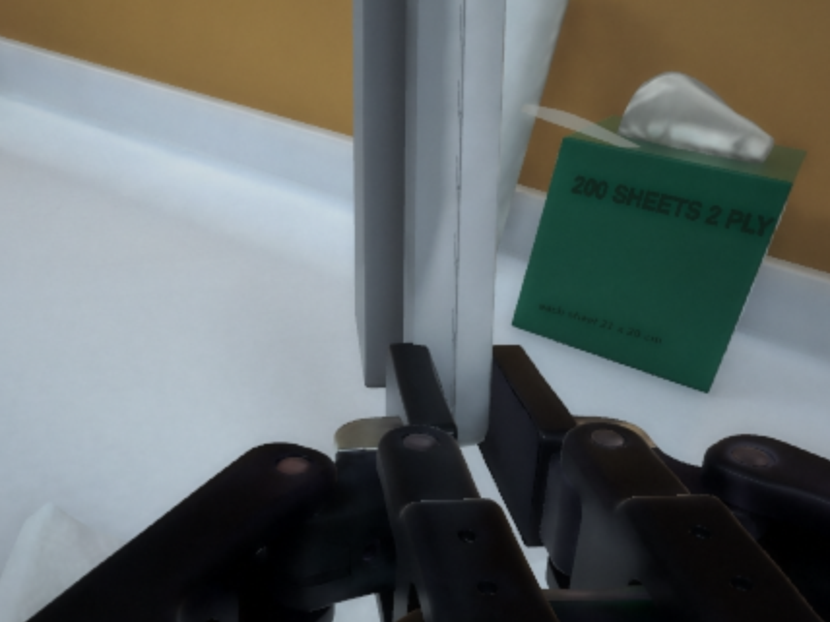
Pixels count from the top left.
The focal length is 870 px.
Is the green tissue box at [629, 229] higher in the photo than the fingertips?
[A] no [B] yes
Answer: [B] yes
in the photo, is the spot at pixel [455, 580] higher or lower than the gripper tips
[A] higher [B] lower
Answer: [B] lower
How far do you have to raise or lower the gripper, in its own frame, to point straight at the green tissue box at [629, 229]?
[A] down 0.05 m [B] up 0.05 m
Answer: [A] down 0.05 m
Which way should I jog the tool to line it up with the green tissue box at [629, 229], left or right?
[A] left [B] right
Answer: [B] right
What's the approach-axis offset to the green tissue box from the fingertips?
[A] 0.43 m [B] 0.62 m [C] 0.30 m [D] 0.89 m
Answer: [C] 0.30 m
